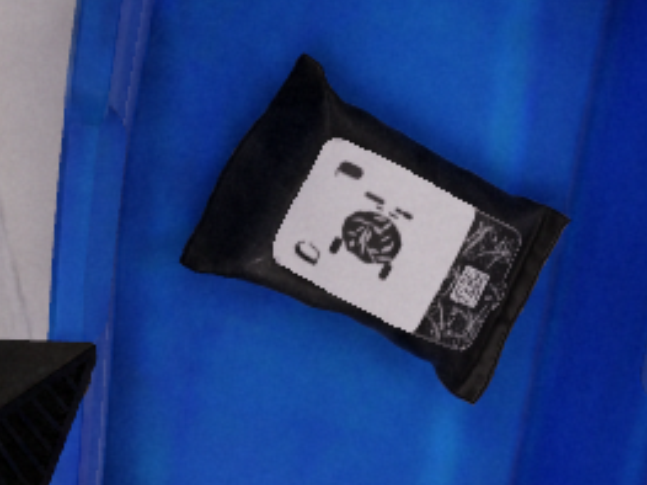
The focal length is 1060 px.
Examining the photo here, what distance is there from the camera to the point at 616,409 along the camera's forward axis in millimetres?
425

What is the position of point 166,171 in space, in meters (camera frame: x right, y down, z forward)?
(-0.060, -0.027, 0.418)

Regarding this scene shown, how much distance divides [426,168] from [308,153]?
45 mm

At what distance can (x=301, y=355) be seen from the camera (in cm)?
44.4

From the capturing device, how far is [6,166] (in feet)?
1.336

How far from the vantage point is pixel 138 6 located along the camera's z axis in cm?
36.5

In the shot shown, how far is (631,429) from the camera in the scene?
41.7cm

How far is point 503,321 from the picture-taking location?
430 millimetres

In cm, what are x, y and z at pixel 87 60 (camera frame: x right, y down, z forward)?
(-7.0, -5.4, 33.0)

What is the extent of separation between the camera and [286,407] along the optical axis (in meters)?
0.447

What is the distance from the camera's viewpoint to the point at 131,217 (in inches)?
16.46

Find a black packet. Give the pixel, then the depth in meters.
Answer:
(362, 222), 0.401 meters
